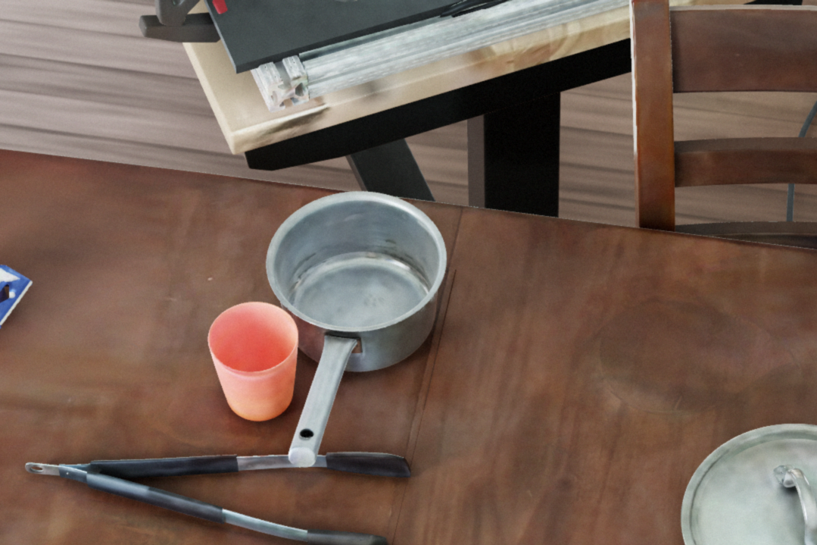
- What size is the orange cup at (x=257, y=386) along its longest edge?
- about 0.10 m
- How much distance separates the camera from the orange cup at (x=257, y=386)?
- about 2.77 m
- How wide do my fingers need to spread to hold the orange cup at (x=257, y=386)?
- about 0.07 m
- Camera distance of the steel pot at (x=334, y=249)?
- about 2.91 m
